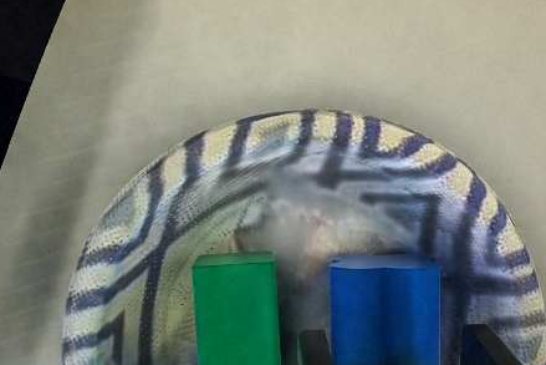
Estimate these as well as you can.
The planar move that aligns the end effector with the spot at column 200, row 8 is 5.7 centimeters left and 9.9 centimeters up.
Distance from the claw tips to the blue clover block located at column 398, row 330 is estimated at 2.1 centimeters.
The distance from the camera to the spot at column 200, row 8 is 20.8 centimeters.
